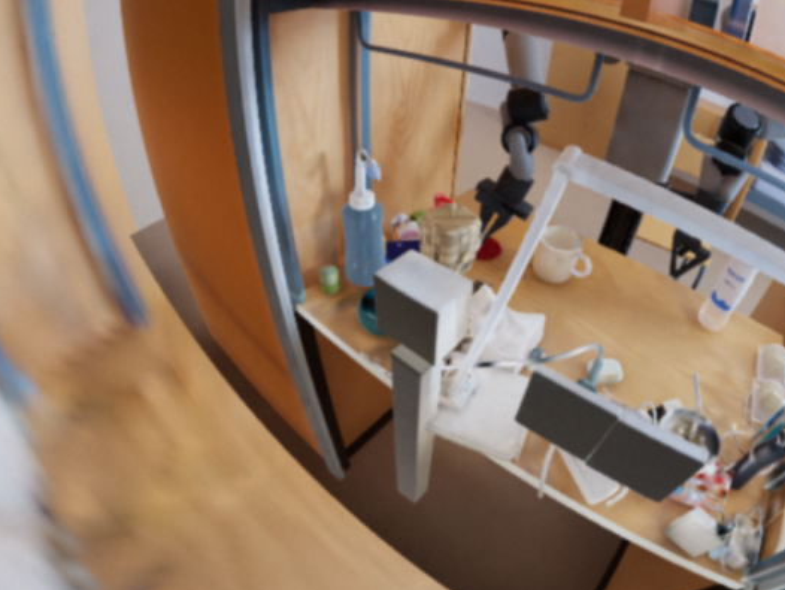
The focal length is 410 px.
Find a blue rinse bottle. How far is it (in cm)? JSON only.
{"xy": [372, 254], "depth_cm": 67.7}
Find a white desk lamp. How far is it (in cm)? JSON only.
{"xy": [482, 392], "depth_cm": 54.2}
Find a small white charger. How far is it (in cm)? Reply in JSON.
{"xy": [703, 535], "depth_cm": 33.5}
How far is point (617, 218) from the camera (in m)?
1.159
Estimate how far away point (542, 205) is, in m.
0.302
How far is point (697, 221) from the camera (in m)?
0.254
